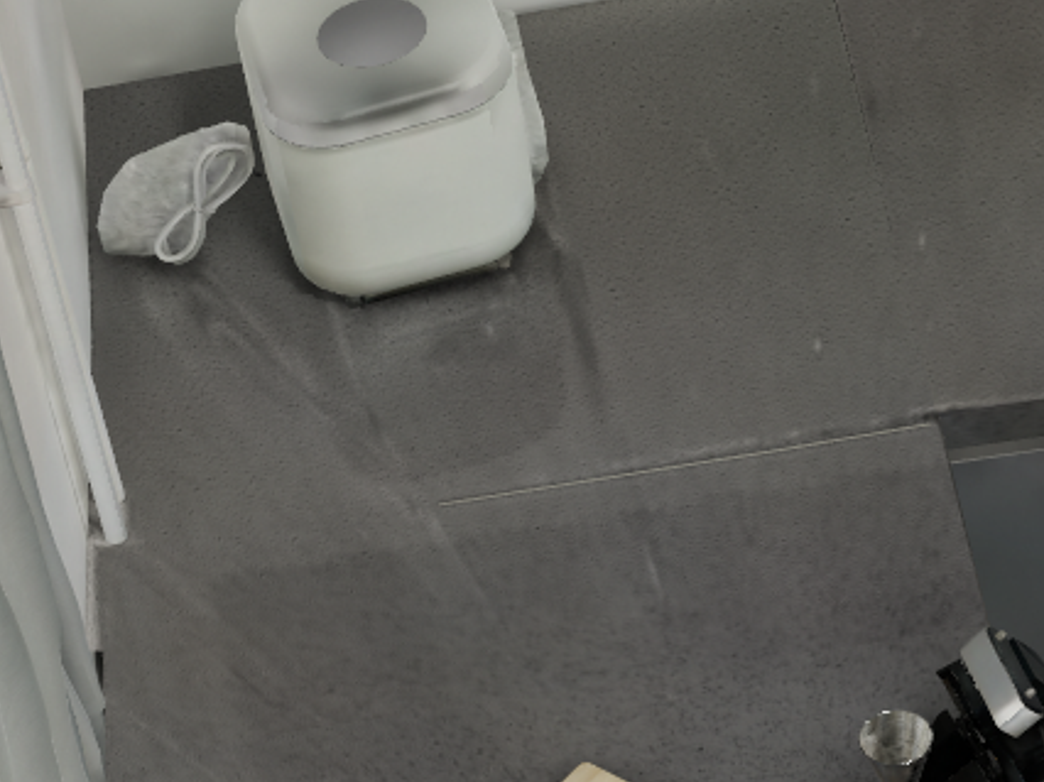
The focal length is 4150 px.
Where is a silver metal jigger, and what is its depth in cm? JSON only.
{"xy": [890, 748], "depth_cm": 268.7}
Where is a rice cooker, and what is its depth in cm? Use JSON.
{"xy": [378, 116], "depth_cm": 308.6}
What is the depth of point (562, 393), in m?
3.112
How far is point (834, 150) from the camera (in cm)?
324.0
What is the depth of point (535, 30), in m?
3.415
